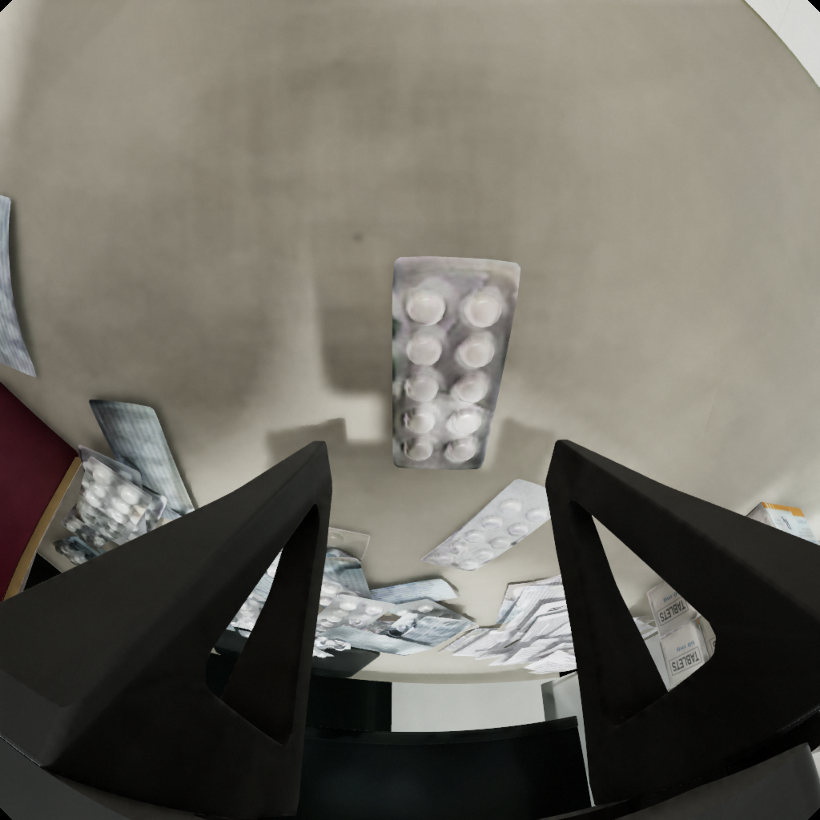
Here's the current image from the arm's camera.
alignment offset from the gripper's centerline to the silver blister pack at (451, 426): 0.6 centimeters to the right, then 1.6 centimeters down.
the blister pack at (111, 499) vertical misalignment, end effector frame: 5.4 centimeters down.
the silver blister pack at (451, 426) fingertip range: 4.3 centimeters.
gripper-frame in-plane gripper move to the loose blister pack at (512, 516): 3.9 centimeters to the right, then 7.1 centimeters down.
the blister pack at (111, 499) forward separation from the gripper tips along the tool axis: 3.2 centimeters.
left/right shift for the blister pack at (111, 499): 14.8 centimeters to the left.
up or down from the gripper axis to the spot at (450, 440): Down.
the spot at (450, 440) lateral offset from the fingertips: 0.7 centimeters to the right.
